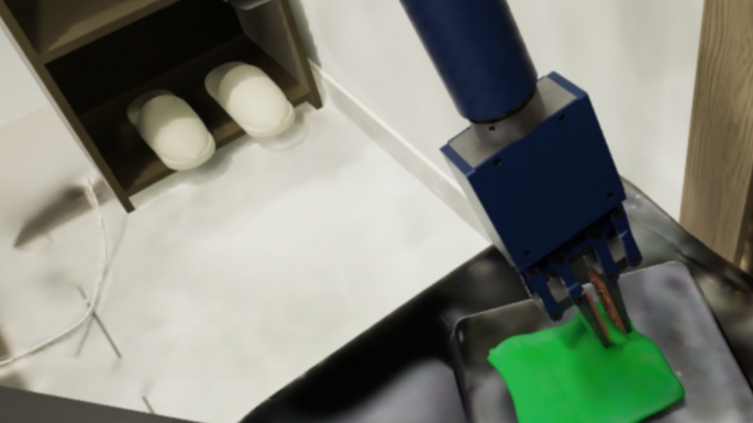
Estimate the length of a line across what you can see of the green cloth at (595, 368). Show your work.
Actual size ≈ 11.4 cm
Opposite edges: (515, 412), (651, 339)
Apparent size = sqrt((651 - 515)^2 + (412 - 339)^2) = 154 px
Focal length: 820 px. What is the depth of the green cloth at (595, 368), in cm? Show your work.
Distance from the camera = focal length * actual size / apparent size = 820 * 11.4 / 154 = 60.7 cm
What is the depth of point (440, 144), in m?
1.335
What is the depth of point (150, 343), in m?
1.328
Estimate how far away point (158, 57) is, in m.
1.683
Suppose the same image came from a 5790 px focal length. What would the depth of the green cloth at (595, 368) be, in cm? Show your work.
Distance from the camera = focal length * actual size / apparent size = 5790 * 11.4 / 154 = 428.6 cm
